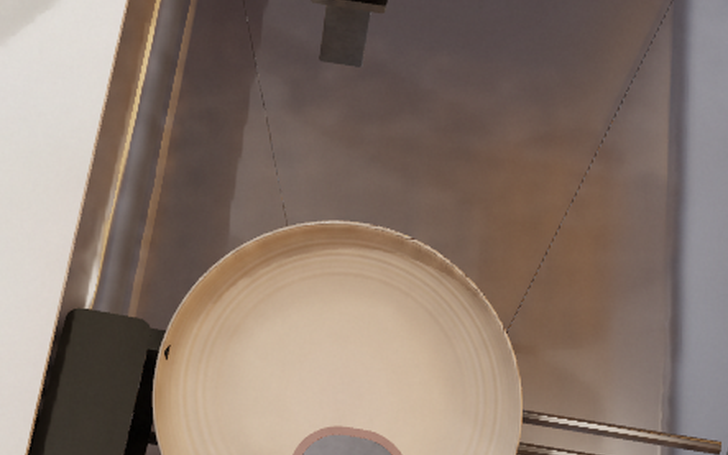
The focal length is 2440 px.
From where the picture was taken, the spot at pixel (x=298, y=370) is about 1.29 m away.
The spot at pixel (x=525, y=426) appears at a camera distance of 1.51 m.
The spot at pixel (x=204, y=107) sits 1.63 m from the camera.
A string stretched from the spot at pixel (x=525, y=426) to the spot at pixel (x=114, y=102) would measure 0.34 m.
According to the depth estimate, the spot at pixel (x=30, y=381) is 1.22 m from the camera.
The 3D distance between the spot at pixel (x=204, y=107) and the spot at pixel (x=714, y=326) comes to 0.38 m.
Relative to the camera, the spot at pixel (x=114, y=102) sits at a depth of 1.37 m.
